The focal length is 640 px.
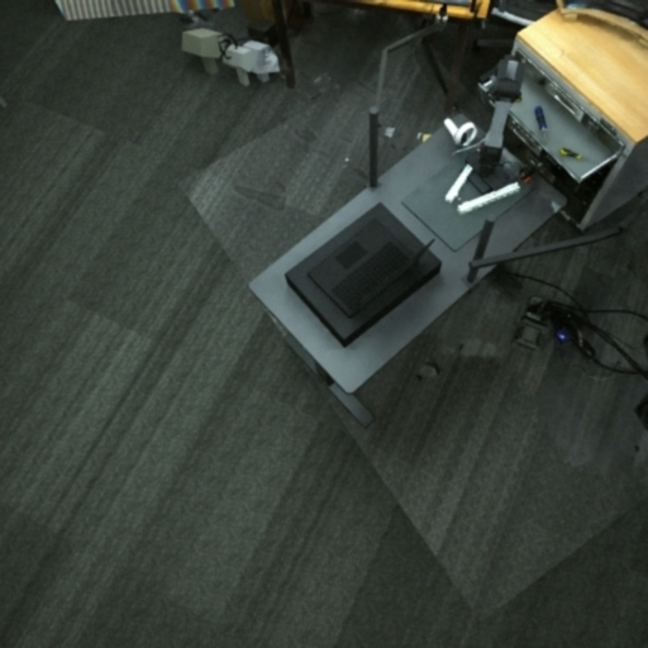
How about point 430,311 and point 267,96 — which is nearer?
point 430,311

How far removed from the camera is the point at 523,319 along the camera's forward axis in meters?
3.197

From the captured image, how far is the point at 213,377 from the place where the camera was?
3205 millimetres

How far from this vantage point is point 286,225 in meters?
3.493

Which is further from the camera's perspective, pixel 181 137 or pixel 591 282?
pixel 181 137

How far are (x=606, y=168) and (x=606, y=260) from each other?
0.688 meters

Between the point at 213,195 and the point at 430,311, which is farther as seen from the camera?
the point at 213,195

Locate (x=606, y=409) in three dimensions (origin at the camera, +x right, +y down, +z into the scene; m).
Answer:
(1.326, 0.400, 3.017)

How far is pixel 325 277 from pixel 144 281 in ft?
4.593

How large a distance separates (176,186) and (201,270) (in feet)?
1.843

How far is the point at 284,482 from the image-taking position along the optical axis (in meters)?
2.993

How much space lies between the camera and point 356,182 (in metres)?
3.565

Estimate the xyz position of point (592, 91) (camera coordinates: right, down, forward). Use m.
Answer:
(1.093, -0.944, 2.617)

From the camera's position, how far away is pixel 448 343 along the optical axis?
3.186 m

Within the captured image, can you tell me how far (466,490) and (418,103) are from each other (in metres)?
2.198

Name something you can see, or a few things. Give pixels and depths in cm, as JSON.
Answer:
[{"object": "hand controller", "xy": [461, 134], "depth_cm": 263.2}, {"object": "drawer", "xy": [582, 114], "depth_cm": 266.9}, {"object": "laptop", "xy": [342, 271], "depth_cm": 241.7}]

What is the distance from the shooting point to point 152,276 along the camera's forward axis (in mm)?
3437

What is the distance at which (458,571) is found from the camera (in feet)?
9.186
